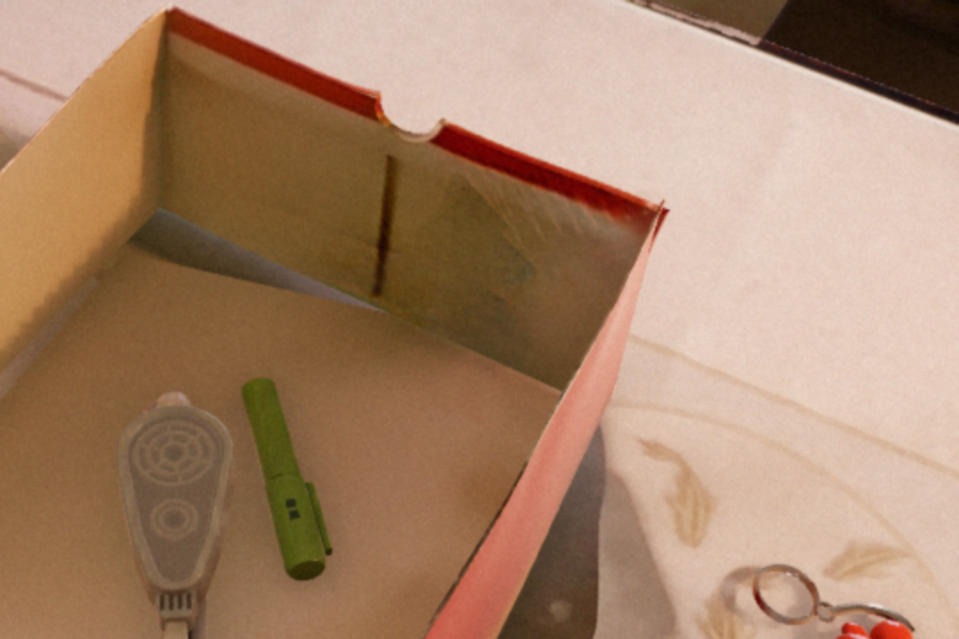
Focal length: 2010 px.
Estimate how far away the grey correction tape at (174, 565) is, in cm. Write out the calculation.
Physical size ≈ 3.4 cm
Opposite edges: (127, 532), (225, 525)
Size in the image = √((225 − 127)² + (532 − 525)²) = 98 px
Depth = focal length × physical size ÷ size in the image = 2010 × 3.4 ÷ 98 = 69.7 cm
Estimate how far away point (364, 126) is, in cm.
73.1
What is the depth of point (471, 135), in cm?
71.0
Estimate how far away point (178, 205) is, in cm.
81.5
